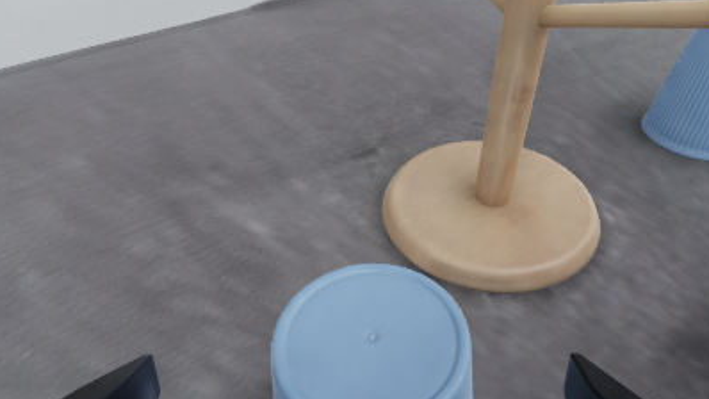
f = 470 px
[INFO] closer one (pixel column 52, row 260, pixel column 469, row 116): pixel column 52, row 260
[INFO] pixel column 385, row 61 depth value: 51.4 cm
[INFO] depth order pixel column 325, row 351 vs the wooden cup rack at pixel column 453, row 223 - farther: the wooden cup rack at pixel column 453, row 223
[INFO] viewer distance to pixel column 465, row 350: 12.5 cm
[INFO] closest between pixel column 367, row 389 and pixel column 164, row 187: pixel column 367, row 389
